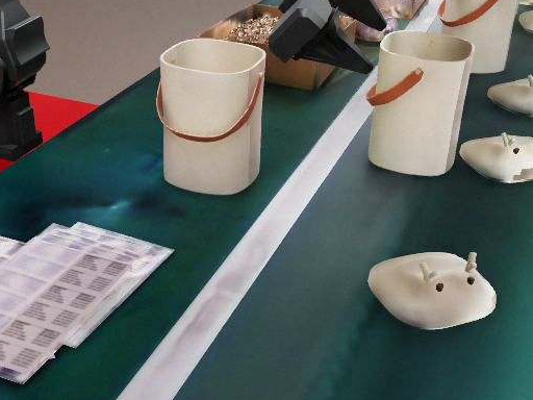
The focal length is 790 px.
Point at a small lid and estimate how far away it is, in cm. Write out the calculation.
Location: (491, 163)
Opposite edges: (505, 132), (511, 182)
Size in pixels = √((511 − 505)² + (182 − 132)²) = 50 px
Physical size ≈ 5.9 cm
Distance from the camera = focal length × physical size ÷ size in pixels = 790 × 5.9 ÷ 50 = 93.2 cm
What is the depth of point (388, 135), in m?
0.920
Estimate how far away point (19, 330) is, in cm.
64.6
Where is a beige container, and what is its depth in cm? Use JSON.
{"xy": [436, 65], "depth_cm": 86.1}
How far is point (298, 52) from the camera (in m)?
0.739
